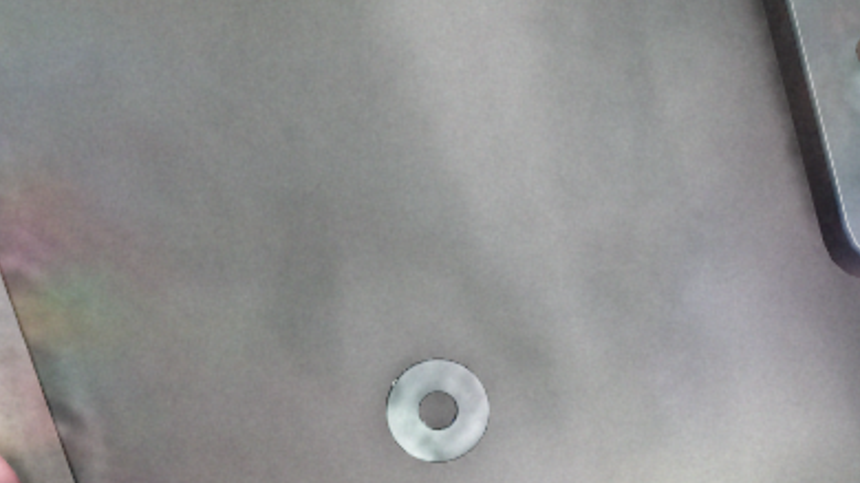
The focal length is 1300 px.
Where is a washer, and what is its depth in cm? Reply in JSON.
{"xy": [461, 393], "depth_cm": 23.5}
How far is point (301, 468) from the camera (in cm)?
23.7
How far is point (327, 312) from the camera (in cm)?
23.5
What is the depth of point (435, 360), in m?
0.235
